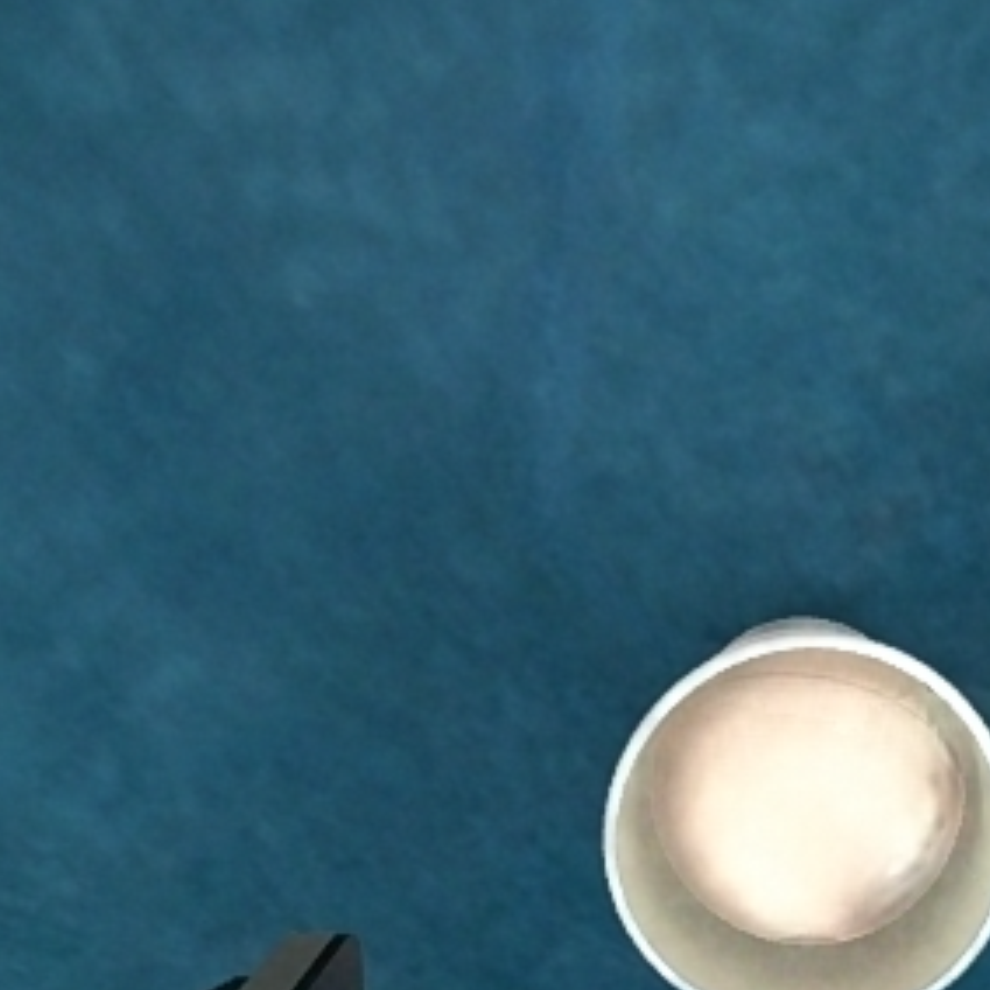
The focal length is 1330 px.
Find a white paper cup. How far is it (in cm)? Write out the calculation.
Pixel: (715, 970)
Edges: (666, 979), (956, 689)
Span in pixels = sqrt((956 - 666)^2 + (979 - 689)^2) = 410 px
Real span: about 7.4 cm
Distance = focal length * real span / span in pixels = 1330 * 7.4 / 410 = 24.0 cm
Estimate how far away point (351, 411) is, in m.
0.31
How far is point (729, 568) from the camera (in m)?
0.31
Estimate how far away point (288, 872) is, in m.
0.33
